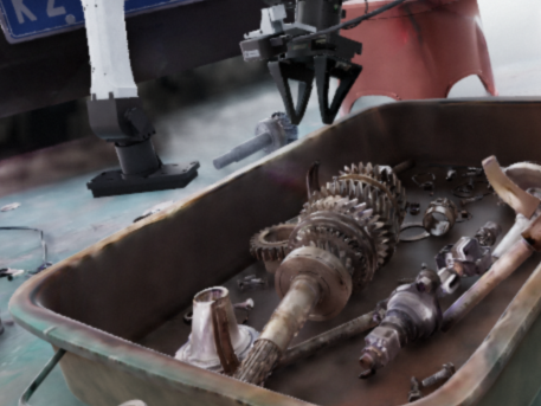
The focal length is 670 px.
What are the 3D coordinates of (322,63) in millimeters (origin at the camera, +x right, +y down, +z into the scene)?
(63, -163, 786)

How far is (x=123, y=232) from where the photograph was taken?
696 mm

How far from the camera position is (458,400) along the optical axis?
0.337 metres

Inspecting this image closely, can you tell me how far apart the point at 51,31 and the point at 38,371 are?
85.4cm

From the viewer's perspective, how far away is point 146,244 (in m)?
0.700

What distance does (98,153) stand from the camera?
5.138 ft

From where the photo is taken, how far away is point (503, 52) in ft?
5.411

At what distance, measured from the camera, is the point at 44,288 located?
612 millimetres

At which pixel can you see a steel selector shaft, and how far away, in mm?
(420, 304), 550 mm

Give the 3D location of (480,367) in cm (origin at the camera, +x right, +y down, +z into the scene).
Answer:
(11.4, 8.9, 35.8)

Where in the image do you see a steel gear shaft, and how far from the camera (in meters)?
(346,261), 0.631 meters

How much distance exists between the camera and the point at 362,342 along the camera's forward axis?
0.591 m

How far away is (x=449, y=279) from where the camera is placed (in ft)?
1.944
